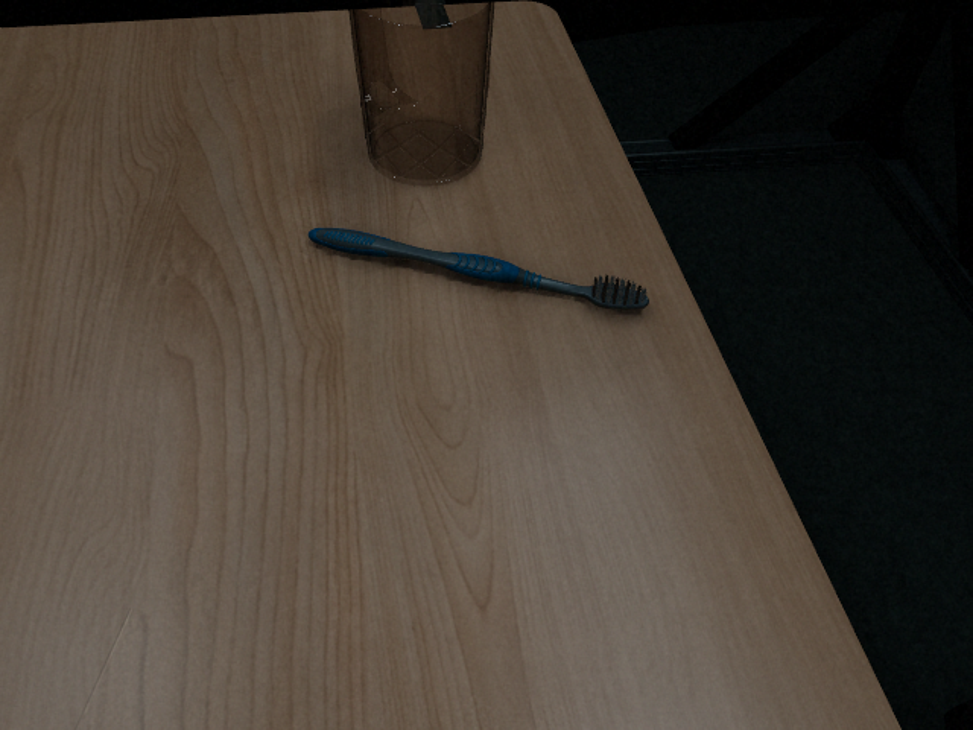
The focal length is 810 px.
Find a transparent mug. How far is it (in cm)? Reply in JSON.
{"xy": [403, 122], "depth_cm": 43.8}
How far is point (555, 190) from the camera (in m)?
0.476
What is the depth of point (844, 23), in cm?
136.3
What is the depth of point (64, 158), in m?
0.477
